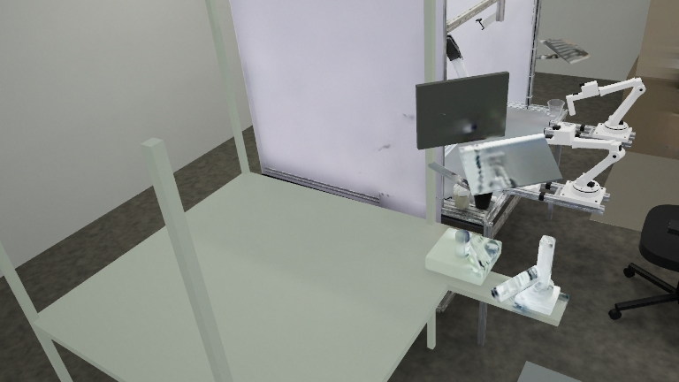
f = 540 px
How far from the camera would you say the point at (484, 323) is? It's roughly 2.60 metres from the lens.
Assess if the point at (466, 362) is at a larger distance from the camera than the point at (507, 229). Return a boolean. False
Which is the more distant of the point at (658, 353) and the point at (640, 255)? The point at (640, 255) is farther.
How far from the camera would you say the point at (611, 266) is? 3.09 metres from the camera.
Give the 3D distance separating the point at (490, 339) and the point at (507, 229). Around 0.96 metres, point to point.
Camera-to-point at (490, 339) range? 2.71 metres, roughly.
